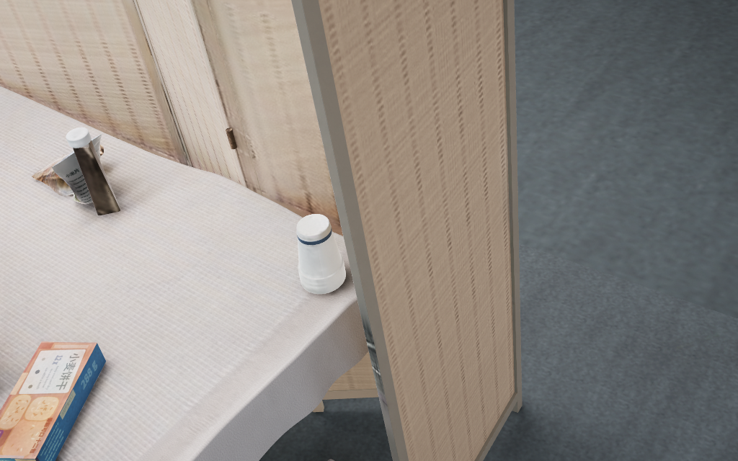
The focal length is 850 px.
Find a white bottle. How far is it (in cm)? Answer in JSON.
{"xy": [315, 270], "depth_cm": 132.5}
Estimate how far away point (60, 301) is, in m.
1.426
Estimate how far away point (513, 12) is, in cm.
133.9
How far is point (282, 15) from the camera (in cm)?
138.4
